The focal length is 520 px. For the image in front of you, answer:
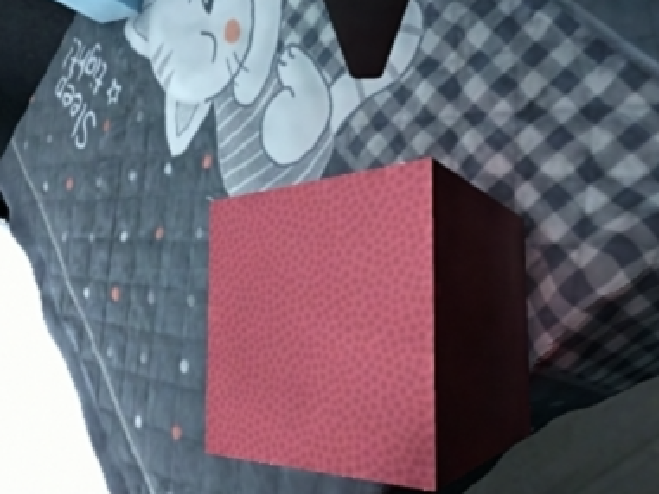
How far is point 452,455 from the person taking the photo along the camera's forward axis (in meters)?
0.152

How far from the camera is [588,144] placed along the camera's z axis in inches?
8.91

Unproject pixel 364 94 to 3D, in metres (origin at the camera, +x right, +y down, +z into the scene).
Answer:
(0.022, -0.087, 0.307)

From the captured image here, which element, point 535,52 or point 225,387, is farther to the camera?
point 535,52

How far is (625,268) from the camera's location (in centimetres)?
20.9

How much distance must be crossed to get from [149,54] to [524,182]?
1.094ft

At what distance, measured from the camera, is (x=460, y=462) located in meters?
0.157

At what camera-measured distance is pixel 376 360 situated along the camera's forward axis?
6.29 inches

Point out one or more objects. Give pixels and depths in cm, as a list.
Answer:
- red cube [388,311]: 16.0 cm

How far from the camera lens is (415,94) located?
0.285m

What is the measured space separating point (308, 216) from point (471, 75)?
0.452ft

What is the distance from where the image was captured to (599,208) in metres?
0.219

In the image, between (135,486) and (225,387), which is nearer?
(225,387)

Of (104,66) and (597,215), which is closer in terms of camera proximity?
(597,215)

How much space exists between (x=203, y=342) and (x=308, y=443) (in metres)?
0.205

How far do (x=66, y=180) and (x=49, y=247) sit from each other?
6.4 centimetres

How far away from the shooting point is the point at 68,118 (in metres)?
0.511

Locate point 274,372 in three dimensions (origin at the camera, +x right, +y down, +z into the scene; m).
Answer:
(-0.019, 0.046, 0.185)
